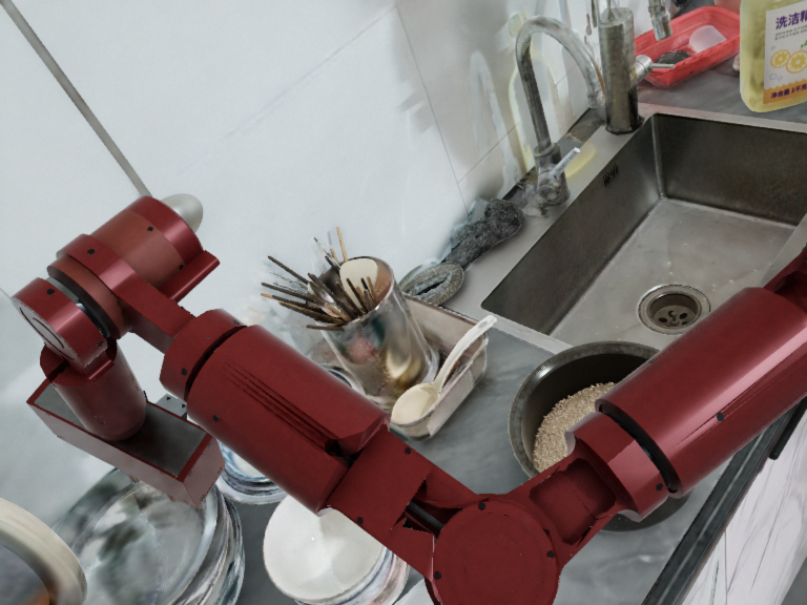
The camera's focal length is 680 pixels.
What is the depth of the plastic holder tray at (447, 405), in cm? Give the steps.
Actual span ≈ 15.3 cm
Edge pixels: (403, 435), (486, 357)
Span in pixels = sqrt((486 - 403)^2 + (435 - 357)^2) = 114 px
Distance = focal length * actual span / span in pixels = 680 * 15.3 / 114 = 91.3 cm
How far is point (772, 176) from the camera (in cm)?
116.0
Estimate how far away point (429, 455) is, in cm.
88.7
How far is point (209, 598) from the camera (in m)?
0.791
